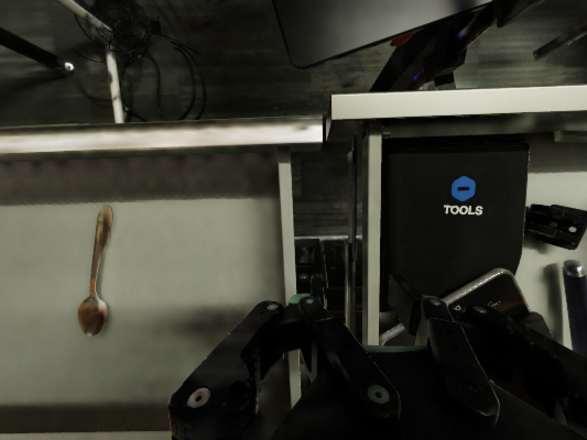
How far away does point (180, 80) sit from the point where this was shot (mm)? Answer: Around 1014 millimeters
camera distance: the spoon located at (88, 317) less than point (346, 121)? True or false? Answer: False
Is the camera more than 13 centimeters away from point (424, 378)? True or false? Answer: False
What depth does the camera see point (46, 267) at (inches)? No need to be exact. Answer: Around 12 inches
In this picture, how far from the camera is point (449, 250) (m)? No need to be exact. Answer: Around 0.21 meters
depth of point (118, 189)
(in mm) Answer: Around 275 millimeters
